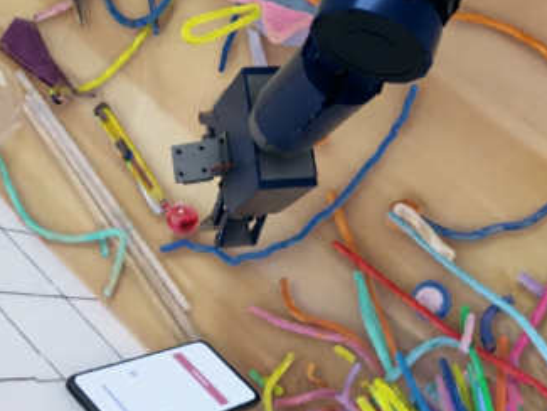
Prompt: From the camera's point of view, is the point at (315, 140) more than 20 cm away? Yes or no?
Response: yes

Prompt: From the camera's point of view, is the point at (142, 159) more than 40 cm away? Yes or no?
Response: yes

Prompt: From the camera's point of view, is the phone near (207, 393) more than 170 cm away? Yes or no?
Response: no

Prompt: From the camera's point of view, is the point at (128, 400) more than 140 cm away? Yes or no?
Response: no

